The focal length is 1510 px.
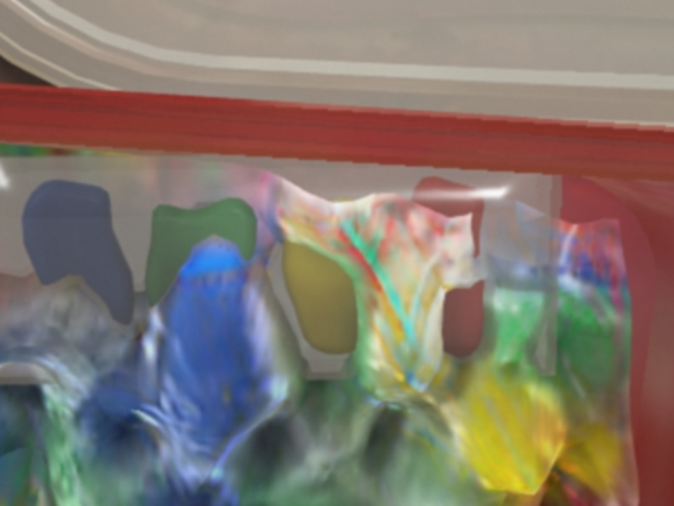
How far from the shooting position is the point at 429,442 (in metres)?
0.204

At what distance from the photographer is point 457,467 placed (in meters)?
0.198

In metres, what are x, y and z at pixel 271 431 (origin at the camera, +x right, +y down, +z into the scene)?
(-0.009, 0.024, 0.201)

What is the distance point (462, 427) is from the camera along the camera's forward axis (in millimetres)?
196

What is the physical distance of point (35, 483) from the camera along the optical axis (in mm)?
201

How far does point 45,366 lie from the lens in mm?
192

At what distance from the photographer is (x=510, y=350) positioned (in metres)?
0.195

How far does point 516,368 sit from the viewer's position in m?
0.196

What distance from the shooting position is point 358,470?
20.4cm

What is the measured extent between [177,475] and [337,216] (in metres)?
0.040

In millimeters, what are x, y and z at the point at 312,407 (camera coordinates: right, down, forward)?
(-3, 20, 197)

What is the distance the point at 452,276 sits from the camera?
0.190 m

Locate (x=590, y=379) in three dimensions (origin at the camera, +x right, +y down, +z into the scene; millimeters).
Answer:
(34, 17, 203)
